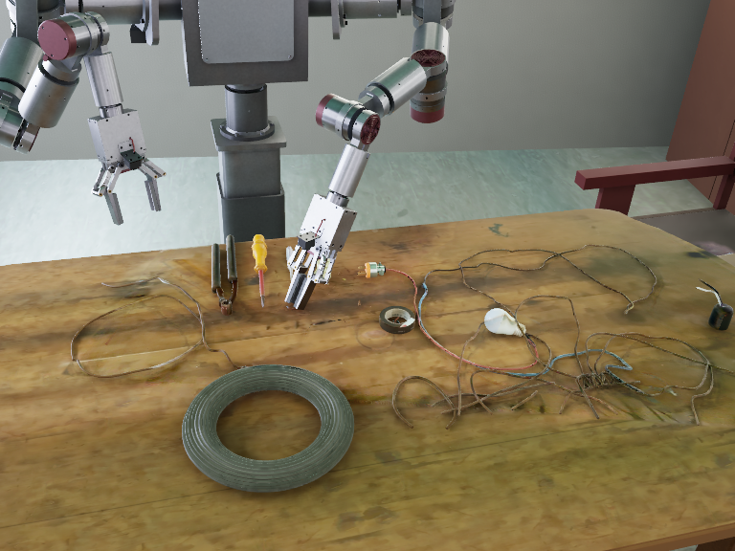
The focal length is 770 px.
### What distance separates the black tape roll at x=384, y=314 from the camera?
Roughly 1.46 m.

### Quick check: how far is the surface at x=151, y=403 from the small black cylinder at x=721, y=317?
Roughly 1.06 m.

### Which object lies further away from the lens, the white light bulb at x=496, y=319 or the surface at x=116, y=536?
The white light bulb at x=496, y=319.

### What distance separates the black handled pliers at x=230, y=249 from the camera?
Roughly 1.62 m.

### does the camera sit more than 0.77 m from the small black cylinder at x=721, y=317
Yes.

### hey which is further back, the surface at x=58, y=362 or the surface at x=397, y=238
The surface at x=397, y=238.

